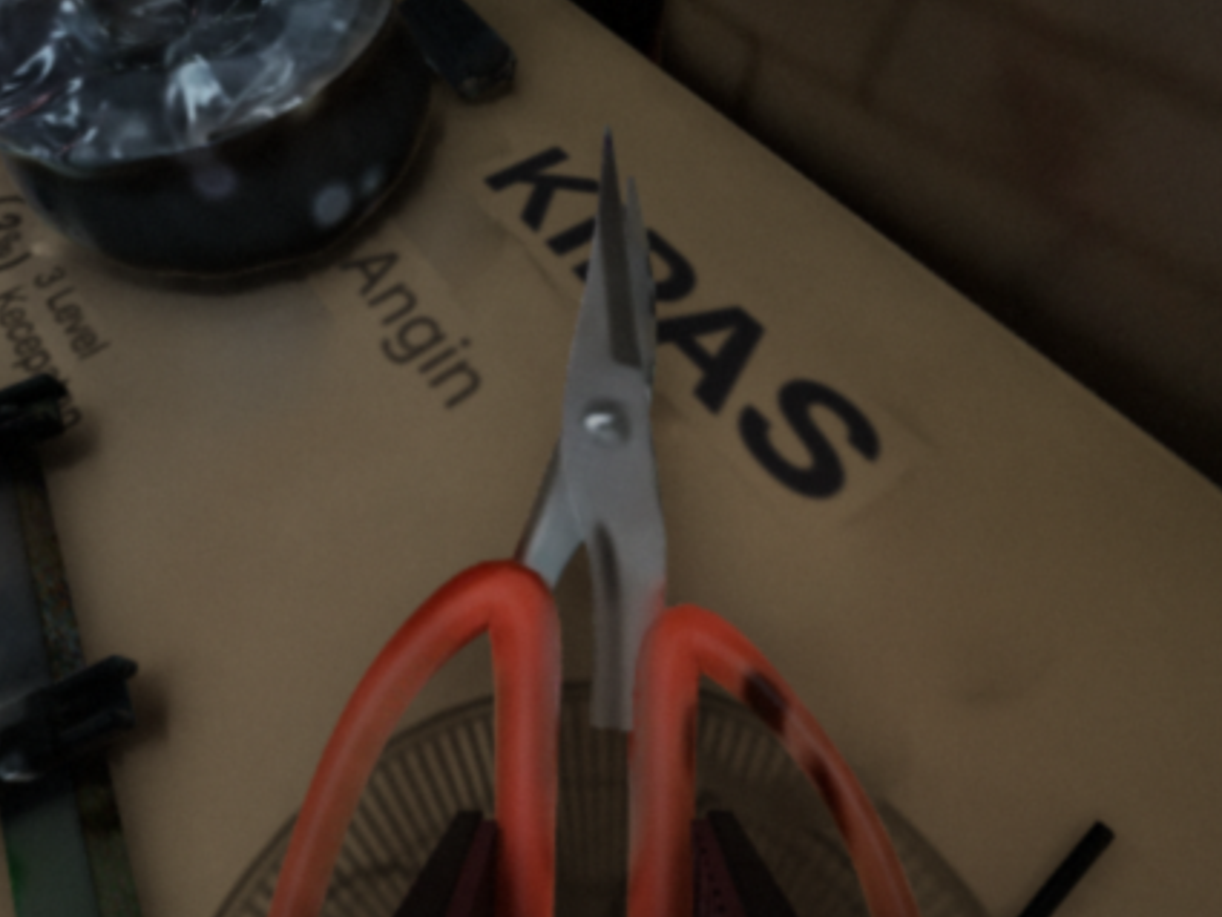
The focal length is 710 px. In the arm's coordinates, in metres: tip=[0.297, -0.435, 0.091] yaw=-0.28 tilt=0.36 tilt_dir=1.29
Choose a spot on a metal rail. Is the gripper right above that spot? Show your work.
Metal rail: pixel (47, 777)
Going straight down, the gripper lands at: (593, 861)
Error right in the image ≈ -0.125 m
Error up in the image ≈ 0.017 m
Image right, in the arm's axes = (cos(yaw), sin(yaw)) = (cos(-0.28), sin(-0.28)) = (0.961, -0.276)
Image up, in the arm's axes = (-sin(yaw), cos(yaw)) = (0.276, 0.961)
Move = error right · image right + error up · image up = -0.125 · (0.961, -0.276) + 0.017 · (0.276, 0.961) = (-0.115, 0.051) m
Target = tip + move = (0.297, -0.435) + (-0.115, 0.051) = (0.182, -0.384) m
Distance to move = √((-0.115)² + 0.051²) = 0.126 m
Lined up (within 0.02 m)? 0.126 ≥ 0.02, so no
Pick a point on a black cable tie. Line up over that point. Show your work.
Black cable tie: pixel (1099, 840)
Going straight down, the gripper lands at: (593, 861)
Error right in the image ≈ 0.119 m
Error up in the image ≈ 0.004 m
Image right, in the arm's axes = (cos(yaw), sin(yaw)) = (cos(-0.28), sin(-0.28)) = (0.961, -0.276)
Image up, in the arm's axes = (-sin(yaw), cos(yaw)) = (0.276, 0.961)
Move = error right · image right + error up · image up = 0.119 · (0.961, -0.276) + 0.004 · (0.276, 0.961) = (0.115, -0.029) m
Target = tip + move = (0.297, -0.435) + (0.115, -0.029) = (0.412, -0.464) m
Distance to move = √(0.115² + (-0.029)²) = 0.119 m
Lined up before the move (within 0.02 m)? 0.119 ≥ 0.02, so no
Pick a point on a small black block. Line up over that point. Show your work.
Small black block: pixel (447, 47)
Going straight down, the gripper lands at: (593, 861)
Error right in the image ≈ -0.057 m
Error up in the image ≈ 0.272 m
Image right, in the arm's axes = (cos(yaw), sin(yaw)) = (cos(-0.28), sin(-0.28)) = (0.961, -0.276)
Image up, in the arm's axes = (-sin(yaw), cos(yaw)) = (0.276, 0.961)
Move = error right · image right + error up · image up = -0.057 · (0.961, -0.276) + 0.272 · (0.276, 0.961) = (0.020, 0.277) m
Target = tip + move = (0.297, -0.435) + (0.020, 0.277) = (0.317, -0.158) m
Distance to move = √(0.020² + 0.277²) = 0.278 m
Lined up before the move (within 0.02 m)? 0.278 ≥ 0.02, so no
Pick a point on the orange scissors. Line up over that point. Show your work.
Orange scissors: pixel (613, 461)
Going straight down, the gripper lands at: (593, 861)
Error right in the image ≈ 0.004 m
Error up in the image ≈ 0.077 m
Image right, in the arm's axes = (cos(yaw), sin(yaw)) = (cos(-0.28), sin(-0.28)) = (0.961, -0.276)
Image up, in the arm's axes = (-sin(yaw), cos(yaw)) = (0.276, 0.961)
Move = error right · image right + error up · image up = 0.004 · (0.961, -0.276) + 0.077 · (0.276, 0.961) = (0.025, 0.073) m
Target = tip + move = (0.297, -0.435) + (0.025, 0.073) = (0.322, -0.362) m
Distance to move = √(0.025² + 0.073²) = 0.077 m
Lined up before the move (within 0.02 m)? 0.077 ≥ 0.02, so no
